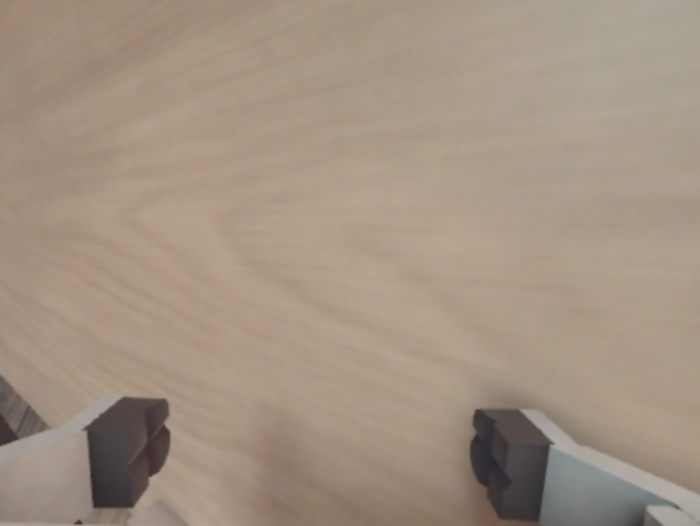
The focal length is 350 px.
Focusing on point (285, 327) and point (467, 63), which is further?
point (285, 327)

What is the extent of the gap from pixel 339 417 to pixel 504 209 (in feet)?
0.291

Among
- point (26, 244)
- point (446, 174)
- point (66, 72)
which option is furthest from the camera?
point (26, 244)

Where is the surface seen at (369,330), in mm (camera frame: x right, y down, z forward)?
(6, 23, 114)

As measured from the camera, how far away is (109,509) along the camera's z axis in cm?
76.7

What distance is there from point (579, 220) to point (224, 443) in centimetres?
17.4

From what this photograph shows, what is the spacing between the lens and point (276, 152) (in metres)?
0.129

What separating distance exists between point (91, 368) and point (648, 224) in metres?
0.330

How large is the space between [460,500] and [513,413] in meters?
0.039

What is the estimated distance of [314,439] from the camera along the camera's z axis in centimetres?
13.2

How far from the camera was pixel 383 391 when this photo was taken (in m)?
0.113

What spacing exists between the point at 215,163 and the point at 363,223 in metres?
0.079

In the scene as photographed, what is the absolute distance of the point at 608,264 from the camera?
0.079 meters

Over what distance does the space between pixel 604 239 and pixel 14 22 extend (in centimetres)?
40.7

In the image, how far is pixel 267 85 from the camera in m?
0.129

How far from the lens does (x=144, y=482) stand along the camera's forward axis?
2.88 inches

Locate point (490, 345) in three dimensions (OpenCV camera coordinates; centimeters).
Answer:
(3.7, 2.2, 9.4)

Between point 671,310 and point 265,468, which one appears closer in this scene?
point 671,310

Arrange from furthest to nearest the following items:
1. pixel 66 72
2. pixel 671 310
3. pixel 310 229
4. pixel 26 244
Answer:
1. pixel 26 244
2. pixel 66 72
3. pixel 310 229
4. pixel 671 310

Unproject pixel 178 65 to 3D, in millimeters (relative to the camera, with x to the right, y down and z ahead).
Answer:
(-78, -87, 157)

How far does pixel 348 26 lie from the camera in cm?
10.9

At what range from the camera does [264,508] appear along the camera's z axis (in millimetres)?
154

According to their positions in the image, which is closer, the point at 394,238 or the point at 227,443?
the point at 394,238
